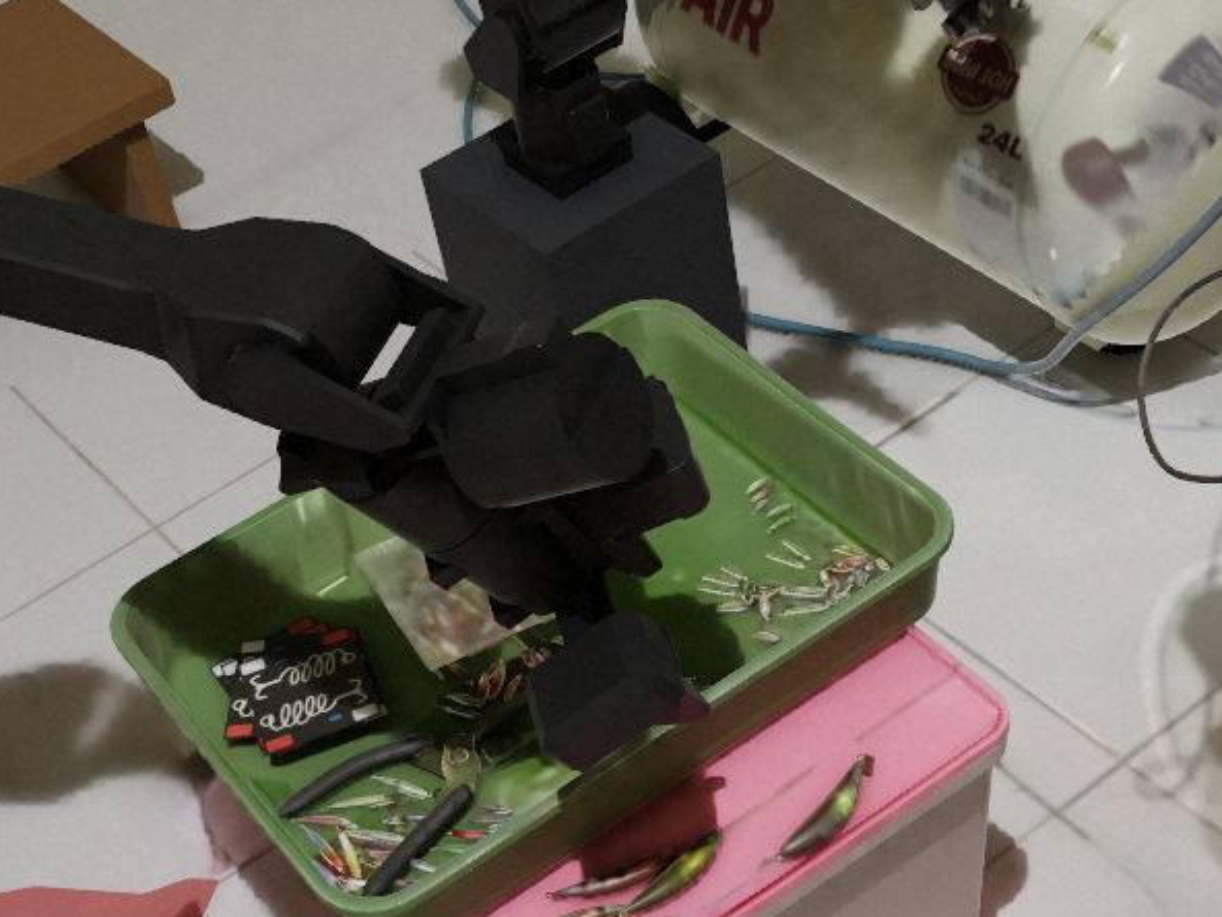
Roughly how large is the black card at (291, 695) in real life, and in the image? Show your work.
Real span: about 5.9 cm
Opposite edges: (252, 710), (364, 670)
Span in the image = sqrt((364 - 252)^2 + (710 - 670)^2) = 119 px
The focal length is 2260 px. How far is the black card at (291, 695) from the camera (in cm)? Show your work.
Depth = focal length * real span / span in the image = 2260 * 5.9 / 119 = 112.1 cm
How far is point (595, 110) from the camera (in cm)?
139.5
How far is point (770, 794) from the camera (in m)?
1.055
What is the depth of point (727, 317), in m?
1.518
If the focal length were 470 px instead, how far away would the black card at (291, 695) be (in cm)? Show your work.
Depth = focal length * real span / span in the image = 470 * 5.9 / 119 = 23.3 cm
